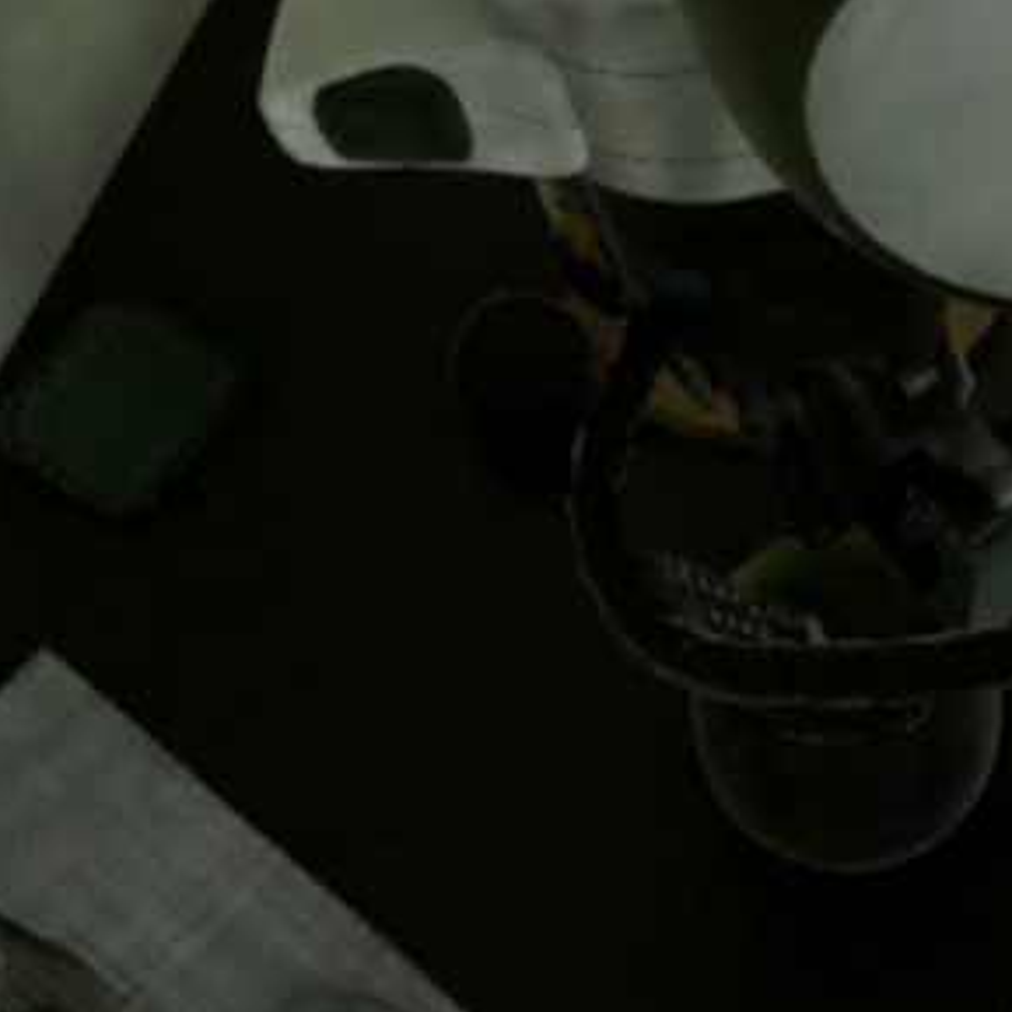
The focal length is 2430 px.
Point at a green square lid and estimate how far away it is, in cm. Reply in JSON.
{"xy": [162, 393], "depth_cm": 101.4}
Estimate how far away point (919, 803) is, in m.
0.797
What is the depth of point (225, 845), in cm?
91.2
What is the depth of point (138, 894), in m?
0.909
